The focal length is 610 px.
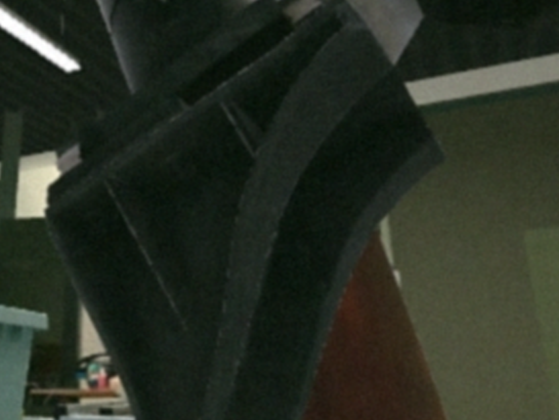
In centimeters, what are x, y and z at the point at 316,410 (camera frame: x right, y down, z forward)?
(1.4, 8.5, 27.3)

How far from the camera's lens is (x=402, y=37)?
0.20 metres

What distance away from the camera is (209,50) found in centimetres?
16.9

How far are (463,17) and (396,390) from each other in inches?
6.60

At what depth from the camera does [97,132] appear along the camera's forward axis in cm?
17.8

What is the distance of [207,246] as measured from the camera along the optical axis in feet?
0.54

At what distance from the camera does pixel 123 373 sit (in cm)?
15.6

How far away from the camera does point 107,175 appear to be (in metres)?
0.16

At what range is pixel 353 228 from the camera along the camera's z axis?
0.20 metres

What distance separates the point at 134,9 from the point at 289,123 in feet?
0.30

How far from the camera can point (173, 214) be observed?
6.73 inches

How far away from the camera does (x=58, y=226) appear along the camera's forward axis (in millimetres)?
163

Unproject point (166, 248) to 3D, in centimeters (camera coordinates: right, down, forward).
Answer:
(-3.2, 1.1, 16.8)

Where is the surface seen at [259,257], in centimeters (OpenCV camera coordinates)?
(-0.6, 1.2, 15.5)
